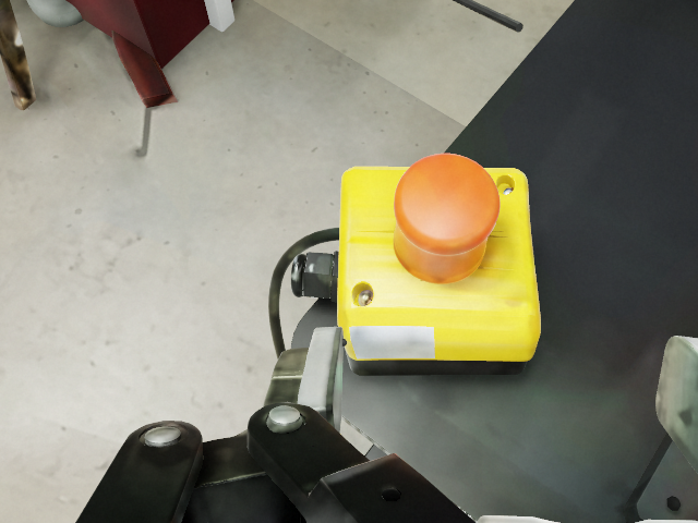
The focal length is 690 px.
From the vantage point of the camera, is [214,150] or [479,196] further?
[214,150]

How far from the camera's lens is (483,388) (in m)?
0.31

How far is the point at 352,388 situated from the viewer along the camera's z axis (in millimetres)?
306

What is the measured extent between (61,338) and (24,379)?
0.266 ft

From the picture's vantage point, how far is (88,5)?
130.5cm

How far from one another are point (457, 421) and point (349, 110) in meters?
1.06

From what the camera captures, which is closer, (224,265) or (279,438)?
(279,438)

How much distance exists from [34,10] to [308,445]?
148.4cm

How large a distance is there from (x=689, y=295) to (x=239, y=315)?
888 millimetres

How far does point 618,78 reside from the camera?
1.237ft

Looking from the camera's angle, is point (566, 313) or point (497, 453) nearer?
point (497, 453)

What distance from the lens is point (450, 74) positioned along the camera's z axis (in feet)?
4.38

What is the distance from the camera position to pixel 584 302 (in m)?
0.32

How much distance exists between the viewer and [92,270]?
46.10 inches

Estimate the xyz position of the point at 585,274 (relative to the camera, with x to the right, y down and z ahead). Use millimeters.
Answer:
(113, 6, 329)

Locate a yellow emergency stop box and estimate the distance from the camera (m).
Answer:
(442, 299), 0.260 m

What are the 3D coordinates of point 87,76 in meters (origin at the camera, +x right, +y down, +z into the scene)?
(-0.493, -0.349, 1.328)

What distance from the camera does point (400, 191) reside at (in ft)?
0.77
